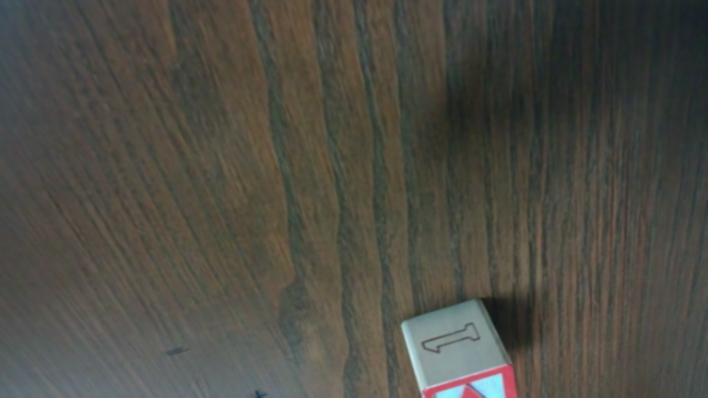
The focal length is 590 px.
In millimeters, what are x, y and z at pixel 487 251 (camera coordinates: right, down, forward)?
(44, 18, 197)

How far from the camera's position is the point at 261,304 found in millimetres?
194

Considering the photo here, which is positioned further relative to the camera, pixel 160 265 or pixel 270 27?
pixel 160 265

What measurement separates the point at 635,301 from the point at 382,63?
14.3 centimetres

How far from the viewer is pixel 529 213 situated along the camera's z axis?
191 millimetres

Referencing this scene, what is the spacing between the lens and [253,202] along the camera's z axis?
0.171 meters

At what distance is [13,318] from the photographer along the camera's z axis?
0.181 metres

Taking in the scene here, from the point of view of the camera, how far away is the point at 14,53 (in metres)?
0.137

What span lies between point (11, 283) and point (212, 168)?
70 millimetres

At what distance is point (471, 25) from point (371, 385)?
0.461 feet

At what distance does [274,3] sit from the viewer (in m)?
0.140

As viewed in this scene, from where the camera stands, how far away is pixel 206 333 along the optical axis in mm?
197

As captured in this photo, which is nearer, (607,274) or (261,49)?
(261,49)

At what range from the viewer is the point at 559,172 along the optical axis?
183 mm

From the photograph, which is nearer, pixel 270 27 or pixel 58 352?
pixel 270 27

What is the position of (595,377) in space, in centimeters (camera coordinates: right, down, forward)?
(10.1, 7.5, 24.9)

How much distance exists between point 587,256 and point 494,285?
0.034m
